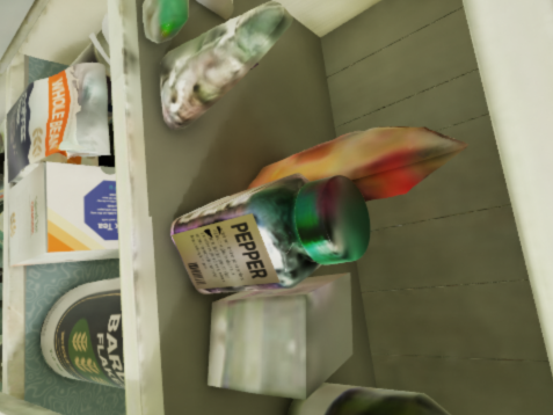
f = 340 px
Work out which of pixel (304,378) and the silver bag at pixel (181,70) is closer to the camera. pixel (304,378)
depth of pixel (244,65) roughly 23.2 cm
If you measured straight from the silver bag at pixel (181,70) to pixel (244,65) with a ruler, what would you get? roughly 5.6 cm
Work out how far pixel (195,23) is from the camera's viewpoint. roughly 33.3 cm
